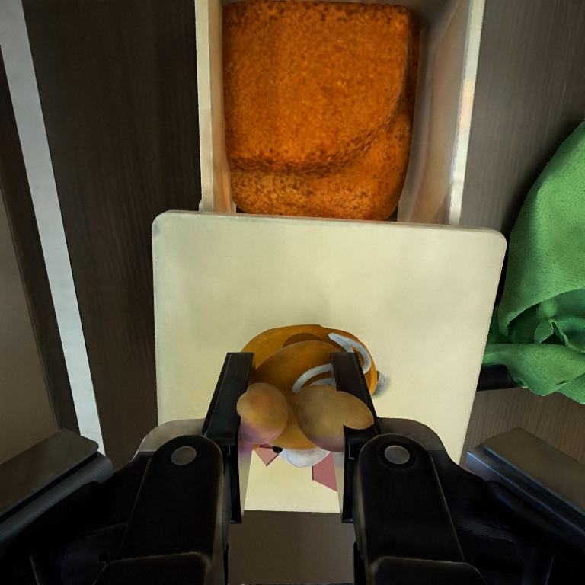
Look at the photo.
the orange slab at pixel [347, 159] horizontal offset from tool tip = Right: 29 millimeters.
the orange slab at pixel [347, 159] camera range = 217 millimeters.
